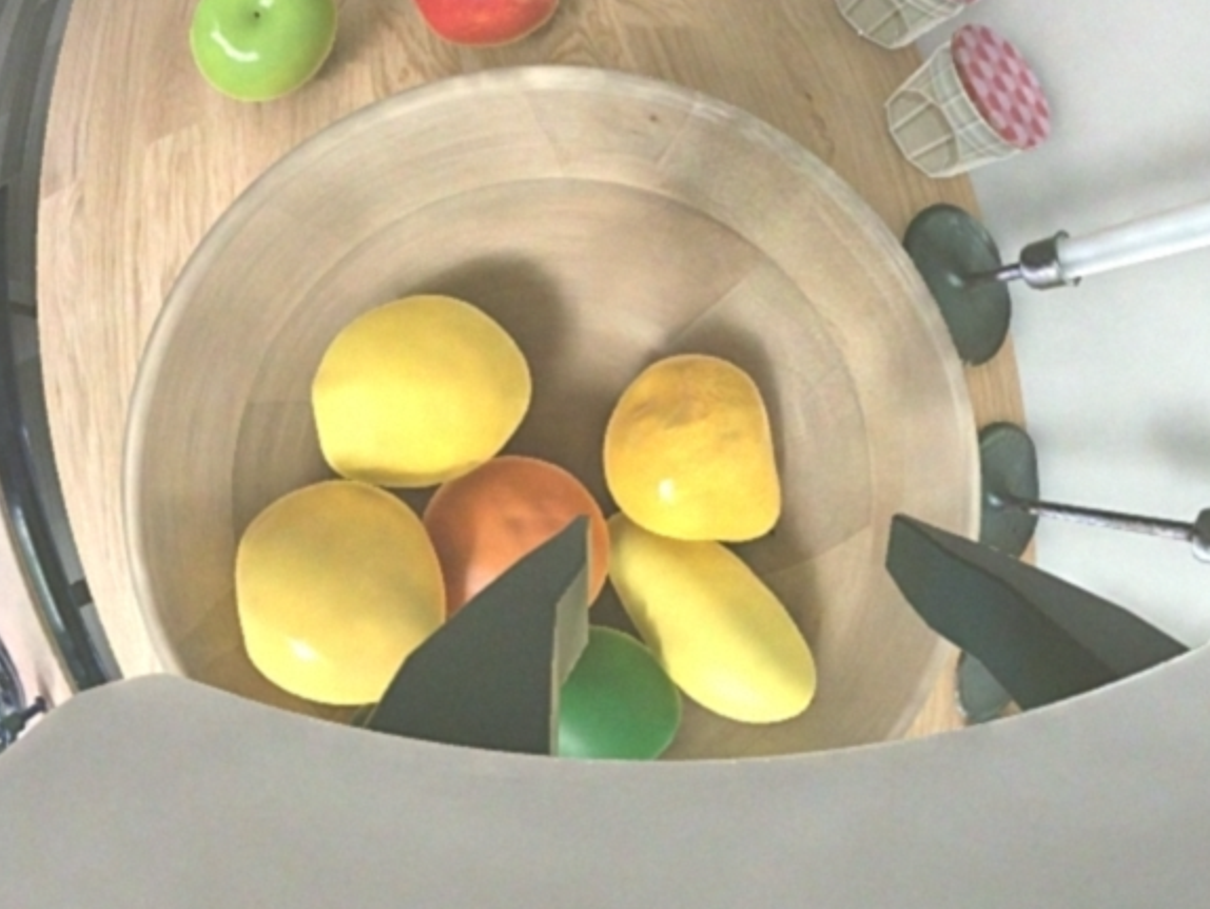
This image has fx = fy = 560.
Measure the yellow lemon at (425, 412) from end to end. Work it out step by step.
Actual size ≈ 6.4 cm
Endpoints: (403, 299), (439, 482)
Size in pixels = √((439 - 403)² + (482 - 299)²) = 187 px
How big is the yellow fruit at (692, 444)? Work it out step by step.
Actual size ≈ 7.2 cm
Endpoints: (692, 354), (692, 539)
Size in pixels = 539 - 354 = 185 px
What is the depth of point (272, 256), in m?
0.16
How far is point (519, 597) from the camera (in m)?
0.10
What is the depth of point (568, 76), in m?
0.16
